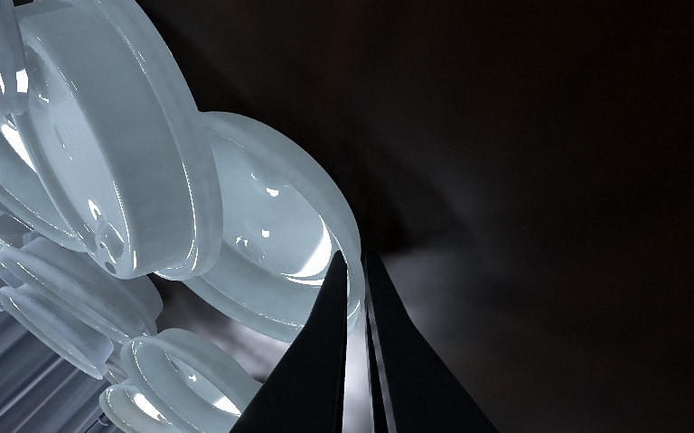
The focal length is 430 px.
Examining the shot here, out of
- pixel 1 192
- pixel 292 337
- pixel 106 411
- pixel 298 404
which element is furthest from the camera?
pixel 106 411

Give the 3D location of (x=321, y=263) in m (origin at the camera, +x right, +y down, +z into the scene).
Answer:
(-0.008, 0.016, 0.139)

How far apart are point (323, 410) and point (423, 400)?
0.017m

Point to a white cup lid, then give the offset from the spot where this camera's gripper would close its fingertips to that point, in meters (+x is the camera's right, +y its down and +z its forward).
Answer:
(112, 86), offset (-0.053, -0.042, -0.035)

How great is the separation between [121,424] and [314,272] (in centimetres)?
35.7

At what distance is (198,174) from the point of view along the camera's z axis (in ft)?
0.320

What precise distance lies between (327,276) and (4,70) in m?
0.090

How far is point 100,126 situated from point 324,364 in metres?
0.067

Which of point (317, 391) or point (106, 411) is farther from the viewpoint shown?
point (106, 411)

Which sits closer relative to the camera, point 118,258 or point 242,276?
point 118,258

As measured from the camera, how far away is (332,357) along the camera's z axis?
0.080m

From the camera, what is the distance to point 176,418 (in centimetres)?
25.6

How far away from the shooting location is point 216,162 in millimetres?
131

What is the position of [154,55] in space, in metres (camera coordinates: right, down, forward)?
(-0.041, -0.035, 0.091)

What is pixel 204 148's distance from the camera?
9.7 centimetres

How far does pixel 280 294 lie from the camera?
16.2 cm

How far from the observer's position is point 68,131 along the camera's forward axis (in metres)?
0.109

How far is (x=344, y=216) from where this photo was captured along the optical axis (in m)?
0.115
